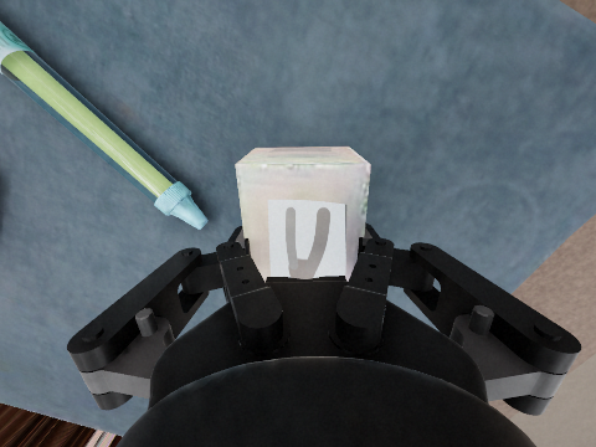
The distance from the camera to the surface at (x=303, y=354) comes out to 6.1 centimetres.
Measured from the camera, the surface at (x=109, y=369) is 6.3 centimetres away.
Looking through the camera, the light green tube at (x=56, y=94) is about 16.8 centimetres away.
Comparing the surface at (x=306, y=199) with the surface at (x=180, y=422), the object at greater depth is the surface at (x=306, y=199).
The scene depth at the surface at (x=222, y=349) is 6.2 centimetres.
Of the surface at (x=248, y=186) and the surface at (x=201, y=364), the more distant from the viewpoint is the surface at (x=248, y=186).
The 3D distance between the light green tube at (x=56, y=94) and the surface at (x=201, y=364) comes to 23.5 centimetres.
